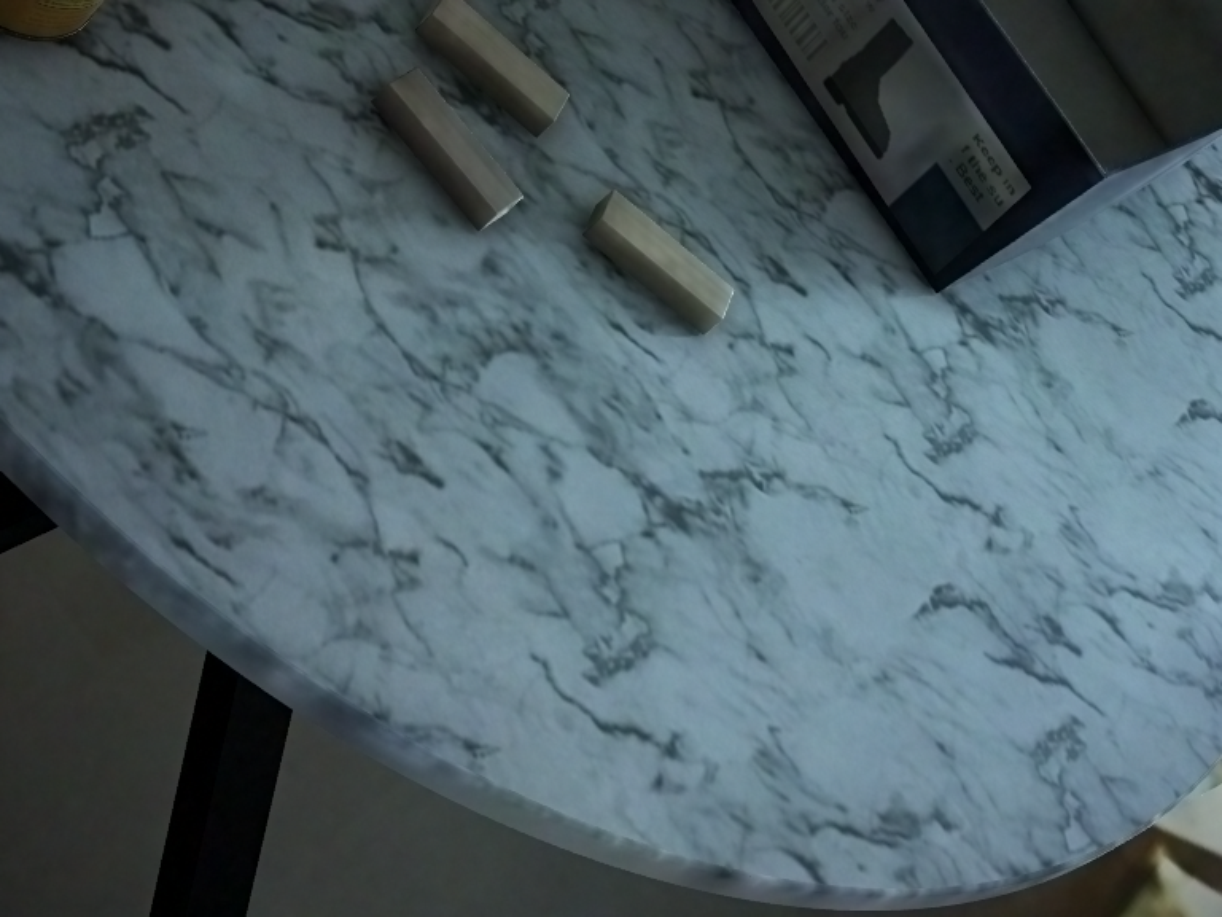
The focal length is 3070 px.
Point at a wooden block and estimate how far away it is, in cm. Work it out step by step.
Location: (467, 190)
Edges: (391, 81), (502, 215)
Apparent span = sqrt((502 - 391)^2 + (215 - 81)^2) = 174 px
True span: about 7.7 cm
Distance from the camera = focal length * true span / apparent span = 3070 * 7.7 / 174 = 135.9 cm
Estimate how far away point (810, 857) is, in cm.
130.0
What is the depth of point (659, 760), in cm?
127.2
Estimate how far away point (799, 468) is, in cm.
143.2
